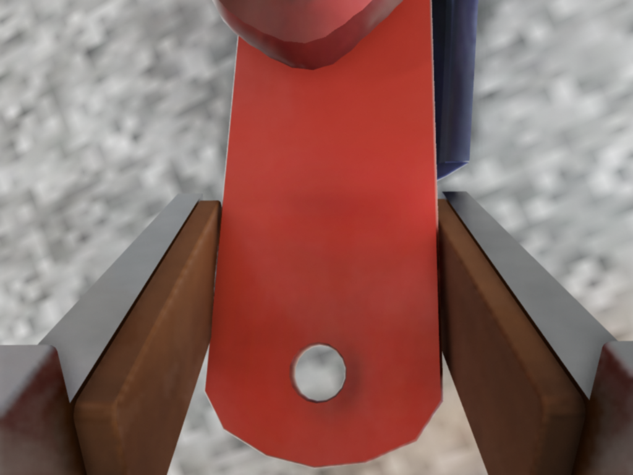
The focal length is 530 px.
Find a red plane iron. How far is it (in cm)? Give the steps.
Pixel: (335, 196)
Edge pixels: (218, 238), (438, 232)
Apparent size = √((438 − 218)² + (238 − 232)²) = 220 px
Actual size ≈ 3.1 cm
Depth = focal length × actual size ÷ apparent size = 530 × 3.1 ÷ 220 = 7.5 cm
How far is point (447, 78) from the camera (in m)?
0.098
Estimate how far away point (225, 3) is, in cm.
6.2
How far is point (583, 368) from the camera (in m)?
0.040
